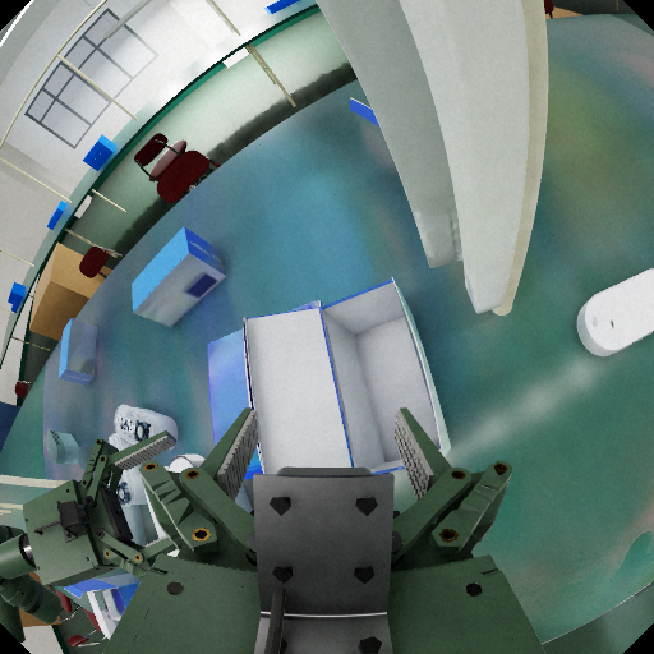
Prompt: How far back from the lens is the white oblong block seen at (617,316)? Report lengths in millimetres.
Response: 234

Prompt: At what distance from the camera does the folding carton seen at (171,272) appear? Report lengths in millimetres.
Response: 483

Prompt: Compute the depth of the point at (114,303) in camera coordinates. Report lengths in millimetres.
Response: 777

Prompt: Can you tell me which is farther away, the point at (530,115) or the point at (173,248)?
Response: point at (173,248)

